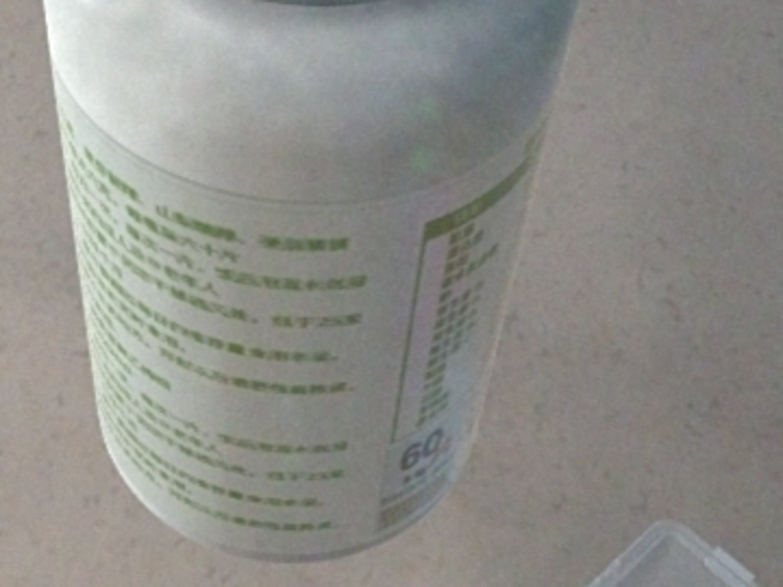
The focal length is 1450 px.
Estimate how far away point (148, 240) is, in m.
0.136
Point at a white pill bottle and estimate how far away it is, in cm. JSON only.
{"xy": [233, 72], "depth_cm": 11.6}
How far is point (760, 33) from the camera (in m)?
0.366
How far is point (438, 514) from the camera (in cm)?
28.3
